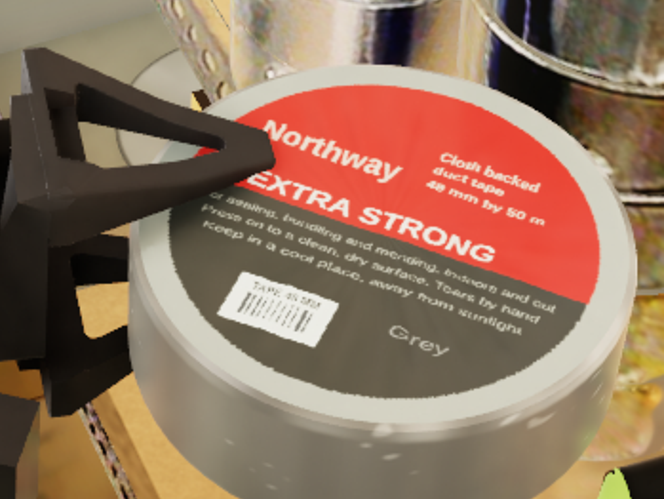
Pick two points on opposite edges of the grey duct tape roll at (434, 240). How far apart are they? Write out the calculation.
Real size ≈ 14.6 cm
Edges: (127, 300), (633, 300)
Apparent size = 633 - 127 = 506 px
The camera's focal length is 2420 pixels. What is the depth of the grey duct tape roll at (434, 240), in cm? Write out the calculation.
Depth = focal length * real size / apparent size = 2420 * 14.6 / 506 = 69.8 cm
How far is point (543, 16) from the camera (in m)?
0.806
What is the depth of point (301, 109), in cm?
75.3
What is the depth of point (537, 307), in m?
0.696
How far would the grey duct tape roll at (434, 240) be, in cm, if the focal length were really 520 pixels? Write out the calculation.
Depth = focal length * real size / apparent size = 520 * 14.6 / 506 = 15.0 cm
